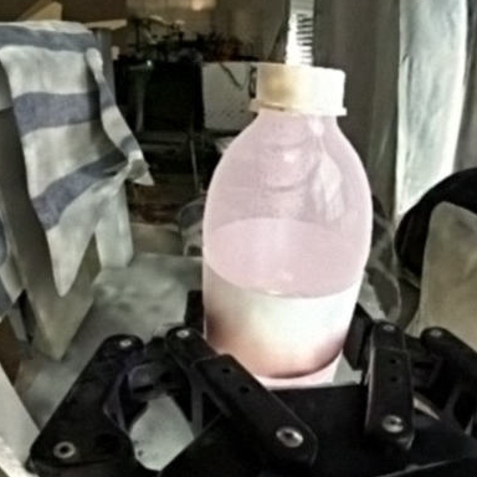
In the end effector frame, the vertical misalignment between the approach axis and the grey striped towel at (x=72, y=152) is 2.8 inches up.
The grey striped towel at (x=72, y=152) lies to the gripper's left.
Along the gripper's pointing direction, the grey striped towel at (x=72, y=152) lies ahead of the fingertips by 3.4 inches.
